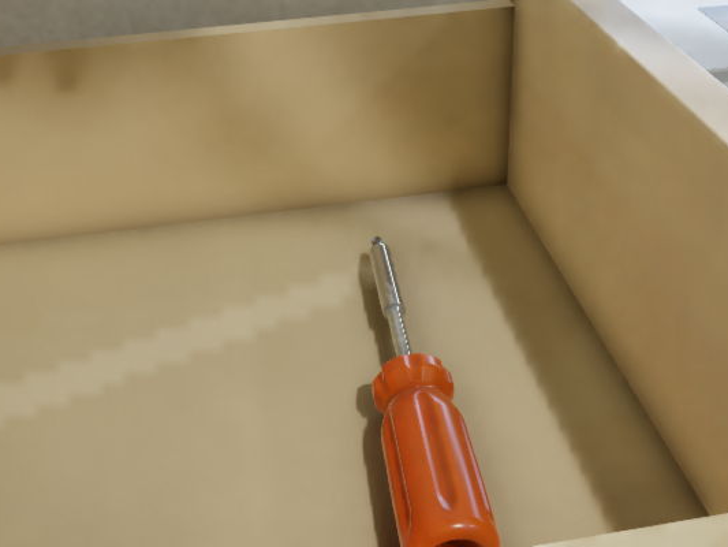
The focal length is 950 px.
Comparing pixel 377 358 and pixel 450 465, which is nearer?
pixel 450 465

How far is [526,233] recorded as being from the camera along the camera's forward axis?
18.27 inches

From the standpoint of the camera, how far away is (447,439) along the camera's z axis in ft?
1.010

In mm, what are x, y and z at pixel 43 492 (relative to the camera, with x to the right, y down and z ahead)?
(-113, 77, 336)

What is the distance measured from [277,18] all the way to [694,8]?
241 mm

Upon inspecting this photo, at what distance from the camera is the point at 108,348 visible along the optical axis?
1.323 feet

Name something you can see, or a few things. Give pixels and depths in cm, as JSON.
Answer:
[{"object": "orange screwdriver", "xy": [413, 424], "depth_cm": 31.5}]

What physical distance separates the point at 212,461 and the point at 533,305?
0.512ft

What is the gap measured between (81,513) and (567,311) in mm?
213

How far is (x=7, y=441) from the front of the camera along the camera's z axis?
0.359 meters

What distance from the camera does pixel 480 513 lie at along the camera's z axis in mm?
284

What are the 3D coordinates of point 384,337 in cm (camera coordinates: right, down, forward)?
(0.9, 2.7, 40.1)

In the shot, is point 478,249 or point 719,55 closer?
point 478,249

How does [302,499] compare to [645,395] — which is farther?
[645,395]

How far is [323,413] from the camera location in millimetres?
363

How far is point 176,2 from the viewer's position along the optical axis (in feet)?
1.795

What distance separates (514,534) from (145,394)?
15.6cm

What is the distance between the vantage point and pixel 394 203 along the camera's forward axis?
0.494m
